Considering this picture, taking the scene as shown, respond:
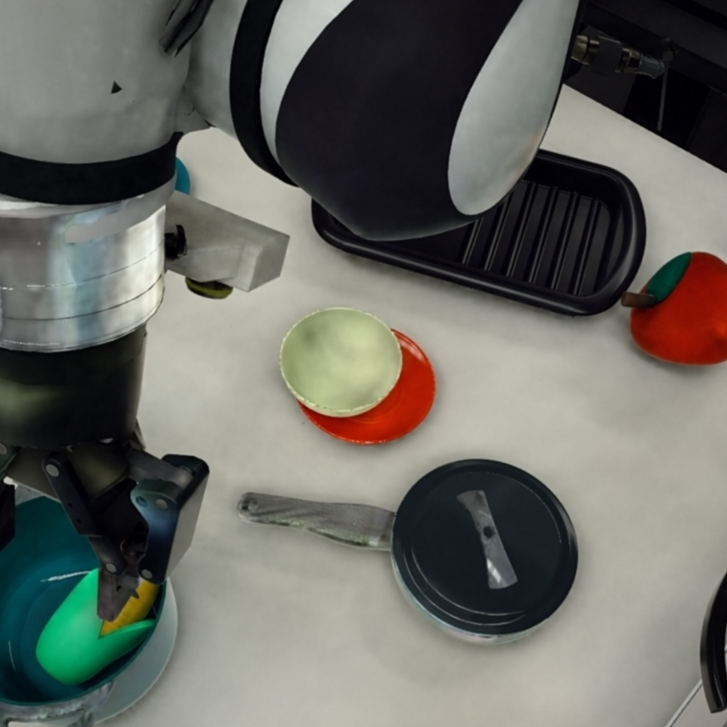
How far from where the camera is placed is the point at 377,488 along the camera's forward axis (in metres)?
0.607

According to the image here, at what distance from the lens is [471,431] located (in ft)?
2.079

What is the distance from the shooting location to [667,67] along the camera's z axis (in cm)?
52.8

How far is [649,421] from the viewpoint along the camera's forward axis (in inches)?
25.34

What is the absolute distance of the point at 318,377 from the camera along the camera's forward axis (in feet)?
2.105

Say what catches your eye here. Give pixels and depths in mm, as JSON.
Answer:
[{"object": "red toy apple", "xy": [707, 320], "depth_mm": 608}, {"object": "pale green bowl", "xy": [337, 346], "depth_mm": 646}, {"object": "dark round lid", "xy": [482, 582], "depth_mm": 538}]

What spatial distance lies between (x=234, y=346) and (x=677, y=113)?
55.0 cm

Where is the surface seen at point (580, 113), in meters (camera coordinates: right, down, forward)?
(0.193, -0.221, 0.812)

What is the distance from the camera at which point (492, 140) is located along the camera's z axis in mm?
281

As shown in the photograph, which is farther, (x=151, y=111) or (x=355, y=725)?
(x=355, y=725)

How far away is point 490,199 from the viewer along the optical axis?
30.6 centimetres

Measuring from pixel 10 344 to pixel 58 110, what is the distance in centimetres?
8.9

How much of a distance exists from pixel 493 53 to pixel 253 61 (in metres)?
0.075

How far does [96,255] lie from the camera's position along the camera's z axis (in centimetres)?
30.4

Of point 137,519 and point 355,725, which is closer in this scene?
point 137,519

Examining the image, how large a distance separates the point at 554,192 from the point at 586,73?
1.386m

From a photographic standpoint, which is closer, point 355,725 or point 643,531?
point 355,725

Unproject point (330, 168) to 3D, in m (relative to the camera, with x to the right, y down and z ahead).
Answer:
(-0.010, -0.060, 0.282)
